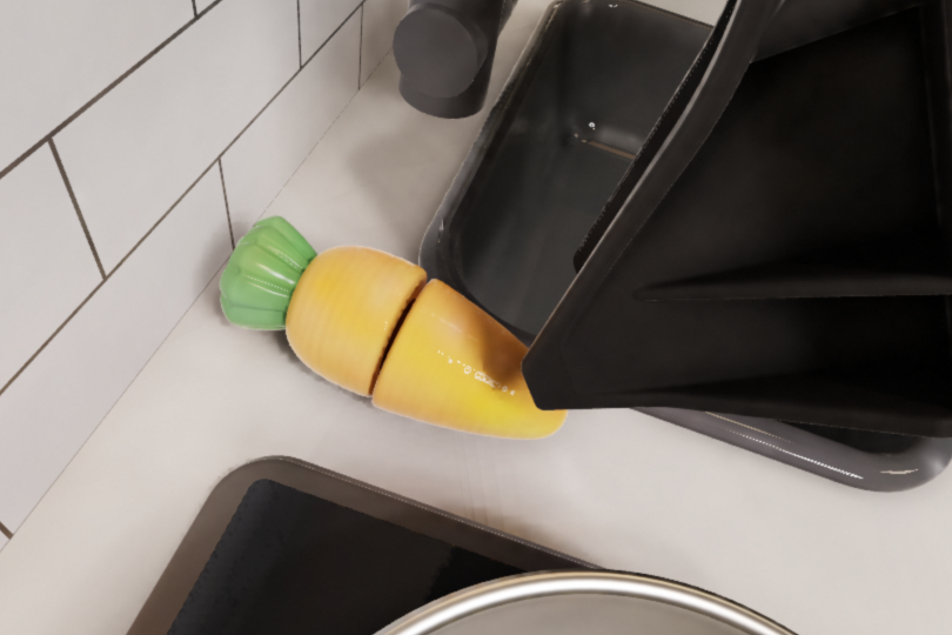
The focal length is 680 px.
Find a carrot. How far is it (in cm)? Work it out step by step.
Location: (467, 372)
Endpoints: (459, 431), (496, 321)
Apparent size = √((496 − 459)² + (431 − 321)²) = 116 px
Physical size ≈ 2.9 cm
Distance from the camera = focal length × physical size / apparent size = 680 × 2.9 / 116 = 17.0 cm
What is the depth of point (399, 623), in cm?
9.9
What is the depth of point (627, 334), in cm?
12.7
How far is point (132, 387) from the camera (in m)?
0.176
